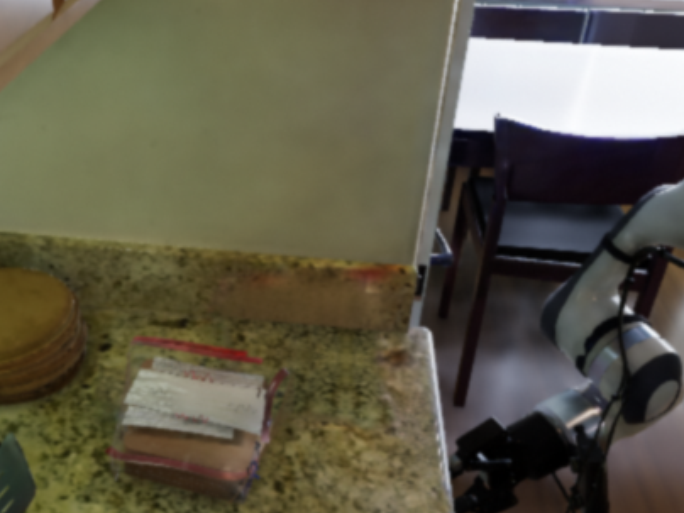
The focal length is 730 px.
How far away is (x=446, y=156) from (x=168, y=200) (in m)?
0.386

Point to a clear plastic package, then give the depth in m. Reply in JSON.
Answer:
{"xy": [185, 415], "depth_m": 0.750}

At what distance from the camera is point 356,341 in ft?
3.236

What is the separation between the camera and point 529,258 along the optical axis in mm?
1935

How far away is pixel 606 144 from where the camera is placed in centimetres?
172.2

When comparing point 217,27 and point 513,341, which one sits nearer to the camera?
point 217,27

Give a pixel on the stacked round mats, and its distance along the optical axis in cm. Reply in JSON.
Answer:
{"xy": [22, 319], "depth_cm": 83.9}

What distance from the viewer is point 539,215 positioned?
208.3 centimetres

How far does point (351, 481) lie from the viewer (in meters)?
0.789

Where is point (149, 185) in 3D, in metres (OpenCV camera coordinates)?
(-0.245, -0.091, 0.917)

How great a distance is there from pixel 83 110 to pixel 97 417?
367 mm

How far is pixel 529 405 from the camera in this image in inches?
87.52

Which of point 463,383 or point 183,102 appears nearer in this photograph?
point 183,102

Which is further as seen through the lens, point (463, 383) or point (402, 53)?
point (463, 383)

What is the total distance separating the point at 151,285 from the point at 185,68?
0.304 meters

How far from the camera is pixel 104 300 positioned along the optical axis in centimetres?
99.3

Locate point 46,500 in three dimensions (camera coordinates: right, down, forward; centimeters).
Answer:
(-30.4, 25.1, 72.9)

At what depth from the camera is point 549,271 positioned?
1.944 meters

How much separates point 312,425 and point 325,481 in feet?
0.265

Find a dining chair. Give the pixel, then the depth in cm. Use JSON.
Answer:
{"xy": [522, 209], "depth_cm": 210.8}
